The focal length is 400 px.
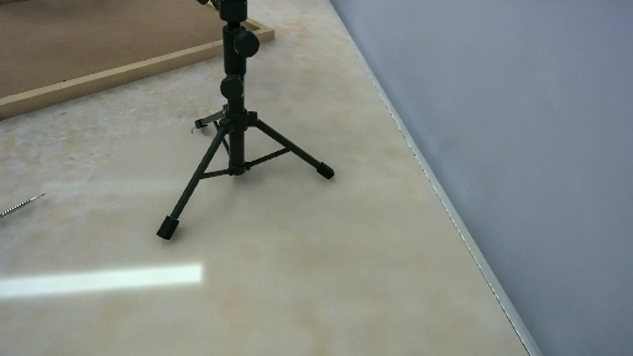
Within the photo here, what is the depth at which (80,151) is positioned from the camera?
1.346 feet

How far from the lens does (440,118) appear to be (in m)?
0.495

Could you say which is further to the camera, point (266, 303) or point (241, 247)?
point (241, 247)

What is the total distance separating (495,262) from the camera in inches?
15.70

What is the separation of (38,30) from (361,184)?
0.534 m

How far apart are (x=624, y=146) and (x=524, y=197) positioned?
0.101m

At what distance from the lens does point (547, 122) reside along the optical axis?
328 mm

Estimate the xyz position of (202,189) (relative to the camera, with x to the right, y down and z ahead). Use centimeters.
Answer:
(-11.1, 1.1, 38.8)

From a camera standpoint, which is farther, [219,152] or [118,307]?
[219,152]

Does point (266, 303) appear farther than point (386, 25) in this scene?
No

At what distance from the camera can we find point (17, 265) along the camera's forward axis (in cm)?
30.4

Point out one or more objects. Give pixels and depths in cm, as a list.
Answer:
- clear handled screwdriver [16,209]: 33.4 cm
- black tripod stand [237,115]: 34.8 cm

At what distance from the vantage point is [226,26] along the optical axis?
30.8 cm

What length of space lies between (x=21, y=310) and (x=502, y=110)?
16.79 inches

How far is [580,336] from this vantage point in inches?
11.88

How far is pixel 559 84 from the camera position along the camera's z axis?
0.315 metres

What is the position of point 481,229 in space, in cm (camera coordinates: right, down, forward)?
(17.3, 5.4, 41.9)

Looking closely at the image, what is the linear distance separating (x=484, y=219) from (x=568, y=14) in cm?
20.1
